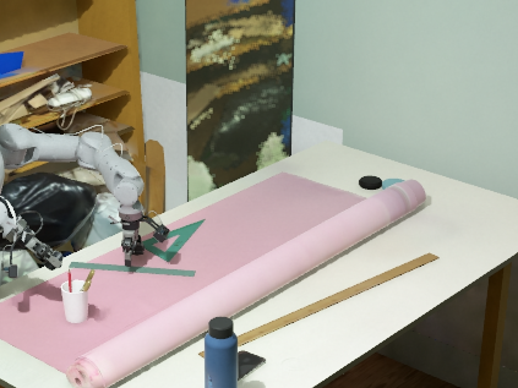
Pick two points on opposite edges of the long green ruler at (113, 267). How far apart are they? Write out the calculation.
Actual size ~ 41.5 cm
Endpoints: (69, 264), (194, 273)
Size in pixels = sqrt((194 - 69)**2 + (273 - 264)**2) = 125 px
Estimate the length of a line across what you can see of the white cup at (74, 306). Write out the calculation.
Actual size ~ 12.8 cm
Endpoints: (74, 280), (74, 322)
Size in pixels = 322 - 280 = 42 px
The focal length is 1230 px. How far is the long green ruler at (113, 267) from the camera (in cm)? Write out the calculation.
Depth = focal length * actual size / size in pixels = 1230 * 41.5 / 125 = 408.4 cm
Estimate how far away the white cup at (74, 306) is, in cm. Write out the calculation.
Depth = focal length * actual size / size in pixels = 1230 * 12.8 / 42 = 374.9 cm
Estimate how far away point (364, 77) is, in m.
4.827
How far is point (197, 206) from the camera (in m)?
4.466
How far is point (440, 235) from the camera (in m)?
4.237
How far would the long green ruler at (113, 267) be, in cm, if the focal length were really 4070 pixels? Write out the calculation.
Depth = focal length * actual size / size in pixels = 4070 * 41.5 / 125 = 1351.2 cm
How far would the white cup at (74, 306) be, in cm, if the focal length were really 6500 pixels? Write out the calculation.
Depth = focal length * actual size / size in pixels = 6500 * 12.8 / 42 = 1981.0 cm
